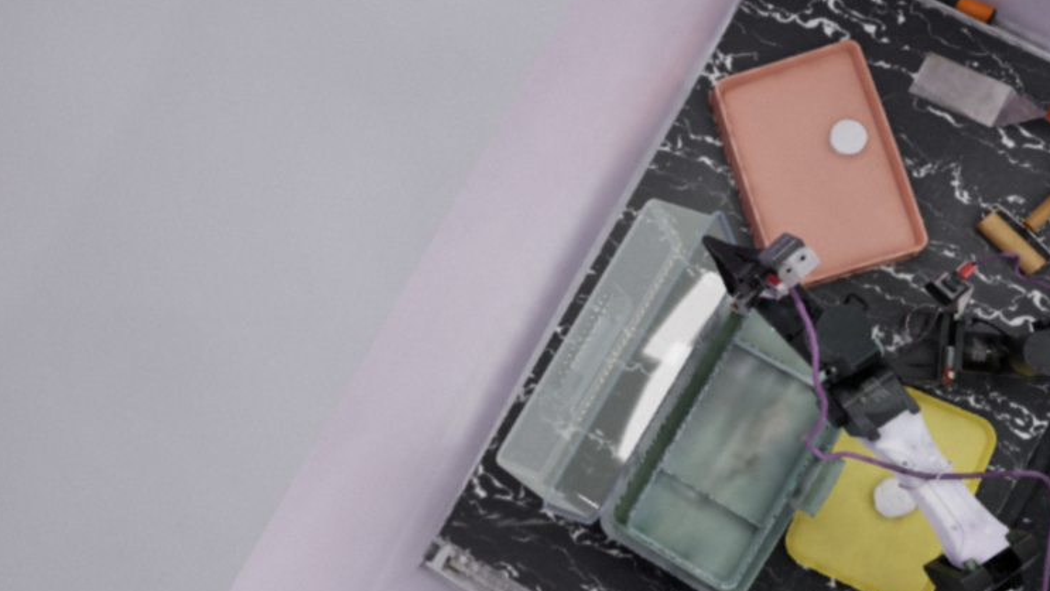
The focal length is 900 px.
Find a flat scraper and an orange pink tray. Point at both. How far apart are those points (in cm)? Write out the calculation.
Flat scraper: pixel (957, 78), depth ≈ 140.0 cm
Orange pink tray: pixel (777, 96), depth ≈ 141.2 cm
Offset across the image ≈ 27.5 cm
Depth offset = 141.2 - 140.0 = 1.2 cm
Straight-line distance = sqrt(offset across the image^2 + depth offset^2) = sqrt(27.5^2 + 1.2^2) = 27.5 cm
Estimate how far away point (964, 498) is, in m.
0.983
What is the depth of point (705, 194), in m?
1.431
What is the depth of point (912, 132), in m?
1.402
